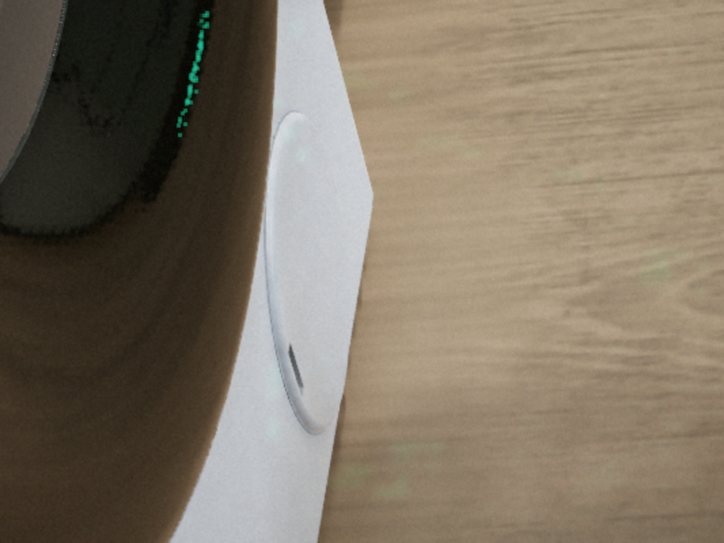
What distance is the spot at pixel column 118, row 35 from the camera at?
66 cm.
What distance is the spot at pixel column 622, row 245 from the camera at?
101 cm.
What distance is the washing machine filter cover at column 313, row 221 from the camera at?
92 cm.
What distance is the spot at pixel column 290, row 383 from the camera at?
88 cm.
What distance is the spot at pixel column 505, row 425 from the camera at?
95 cm.
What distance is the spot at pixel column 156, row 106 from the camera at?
66 cm.
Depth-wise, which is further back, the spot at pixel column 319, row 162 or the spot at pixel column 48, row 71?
The spot at pixel column 319, row 162.
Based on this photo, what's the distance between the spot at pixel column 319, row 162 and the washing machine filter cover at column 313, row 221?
3 cm.
